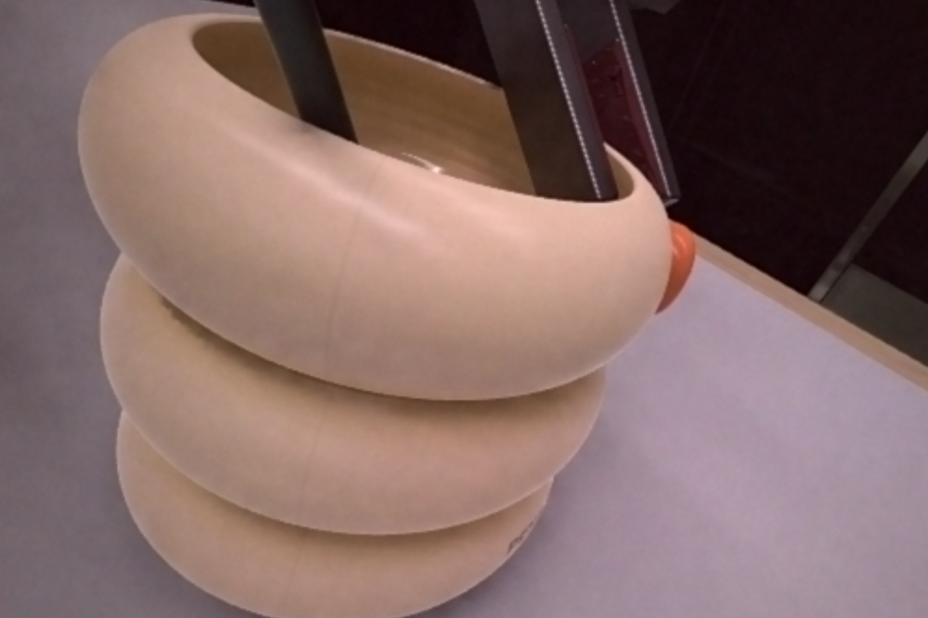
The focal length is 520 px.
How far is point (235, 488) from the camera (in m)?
0.079
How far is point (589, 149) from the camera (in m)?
0.109
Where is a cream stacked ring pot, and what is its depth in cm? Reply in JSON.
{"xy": [341, 470], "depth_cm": 7.7}
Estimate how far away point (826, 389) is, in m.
0.264
